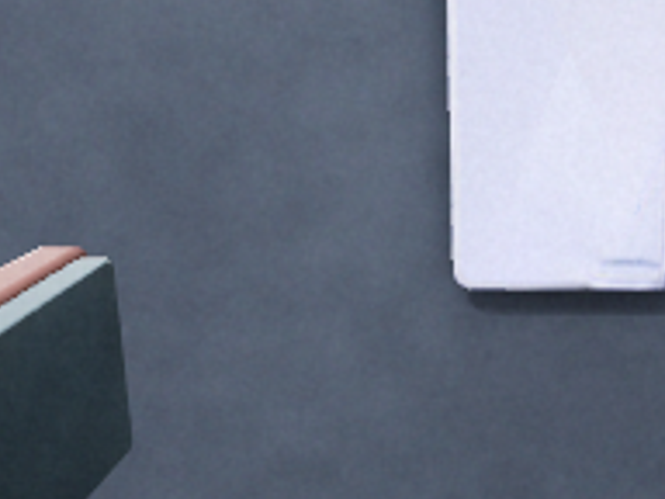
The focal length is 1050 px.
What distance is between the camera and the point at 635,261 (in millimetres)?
318

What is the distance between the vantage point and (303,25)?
329mm

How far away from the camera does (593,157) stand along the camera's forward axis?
0.31 metres

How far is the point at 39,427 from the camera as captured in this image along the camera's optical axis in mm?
92

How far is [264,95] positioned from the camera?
338mm

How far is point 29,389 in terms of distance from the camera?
91mm

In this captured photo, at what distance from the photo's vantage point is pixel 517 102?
0.31 m

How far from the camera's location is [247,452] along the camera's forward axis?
37.5cm

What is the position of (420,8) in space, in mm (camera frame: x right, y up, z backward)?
(28, 74, -320)

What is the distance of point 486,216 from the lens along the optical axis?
32.4 centimetres

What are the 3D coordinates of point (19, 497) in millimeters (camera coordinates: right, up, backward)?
(-23, -19, -89)
